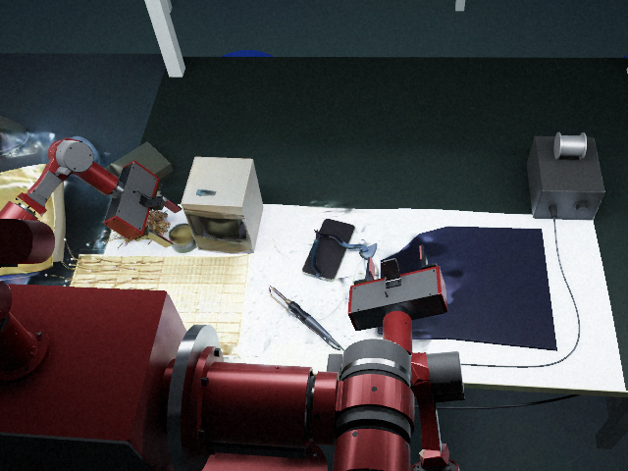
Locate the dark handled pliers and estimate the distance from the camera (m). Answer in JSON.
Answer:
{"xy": [313, 258], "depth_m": 1.502}

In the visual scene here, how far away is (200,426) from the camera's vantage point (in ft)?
2.471

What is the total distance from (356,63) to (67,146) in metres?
0.929

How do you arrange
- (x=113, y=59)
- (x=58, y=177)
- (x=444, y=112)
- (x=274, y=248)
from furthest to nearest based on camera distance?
(x=113, y=59)
(x=444, y=112)
(x=274, y=248)
(x=58, y=177)

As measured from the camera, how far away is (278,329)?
142.7cm

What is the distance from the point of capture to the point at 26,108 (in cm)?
190.2

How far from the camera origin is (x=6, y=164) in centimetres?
177.7

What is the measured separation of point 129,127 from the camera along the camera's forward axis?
1826mm

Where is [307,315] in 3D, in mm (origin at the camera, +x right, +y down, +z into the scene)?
(-14, 170, 1418)

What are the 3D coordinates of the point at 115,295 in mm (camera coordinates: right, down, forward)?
(-232, 70, 779)

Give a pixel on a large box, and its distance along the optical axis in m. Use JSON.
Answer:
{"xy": [237, 181], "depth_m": 1.448}

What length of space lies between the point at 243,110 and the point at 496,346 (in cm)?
92.8

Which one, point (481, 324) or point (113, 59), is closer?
point (481, 324)

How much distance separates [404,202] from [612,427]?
88.0 cm

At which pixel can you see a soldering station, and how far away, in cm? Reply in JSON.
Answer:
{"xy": [576, 192], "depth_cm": 145.9}

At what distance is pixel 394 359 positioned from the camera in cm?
78.5

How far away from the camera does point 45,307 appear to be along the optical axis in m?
0.777

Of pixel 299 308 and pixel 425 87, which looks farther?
pixel 425 87

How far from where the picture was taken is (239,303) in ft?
4.820

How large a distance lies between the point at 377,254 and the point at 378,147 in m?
0.332
